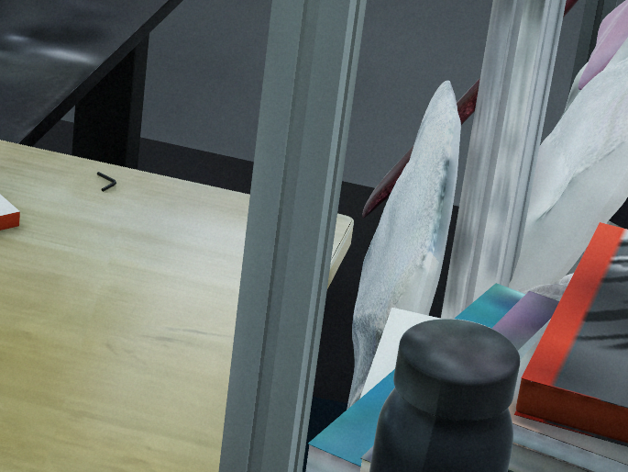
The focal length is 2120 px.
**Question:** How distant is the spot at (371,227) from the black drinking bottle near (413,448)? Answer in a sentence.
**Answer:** Going straight from the black drinking bottle near (413,448) to the spot at (371,227) covers 2.13 meters.

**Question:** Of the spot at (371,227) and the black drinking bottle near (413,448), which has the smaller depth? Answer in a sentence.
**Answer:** Comparing the spot at (371,227) and the black drinking bottle near (413,448), the smaller distance from the camera belongs to the black drinking bottle near (413,448).

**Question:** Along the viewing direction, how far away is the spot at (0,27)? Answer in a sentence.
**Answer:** The distance between the lens and the spot at (0,27) is 2.07 meters.

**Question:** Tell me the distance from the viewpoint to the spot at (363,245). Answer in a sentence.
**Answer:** The range from the camera to the spot at (363,245) is 3.25 meters.

